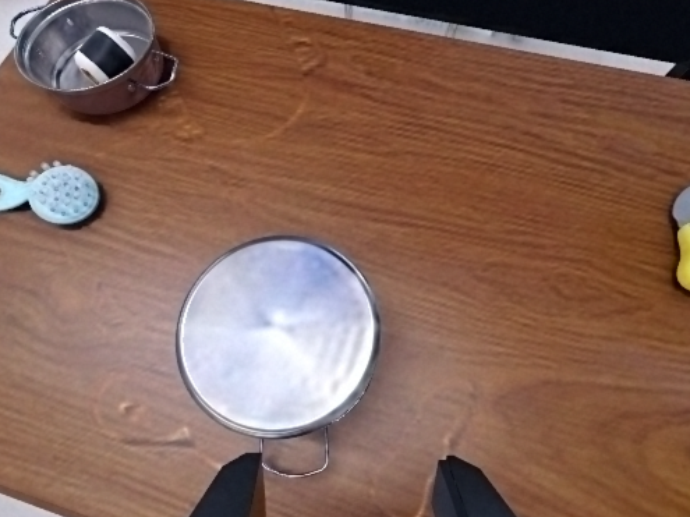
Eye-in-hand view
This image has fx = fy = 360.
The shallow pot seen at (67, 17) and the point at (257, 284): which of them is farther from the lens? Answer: The shallow pot seen at (67, 17).
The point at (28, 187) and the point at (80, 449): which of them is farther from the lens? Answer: The point at (28, 187).
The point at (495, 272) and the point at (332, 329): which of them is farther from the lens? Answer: The point at (495, 272).
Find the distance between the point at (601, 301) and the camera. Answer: Around 22.5 cm.
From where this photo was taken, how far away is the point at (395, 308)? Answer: Around 22.4 cm.
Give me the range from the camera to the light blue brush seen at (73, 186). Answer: Around 24.1 cm.
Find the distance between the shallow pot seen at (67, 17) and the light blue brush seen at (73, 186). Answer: Around 15.7 cm.
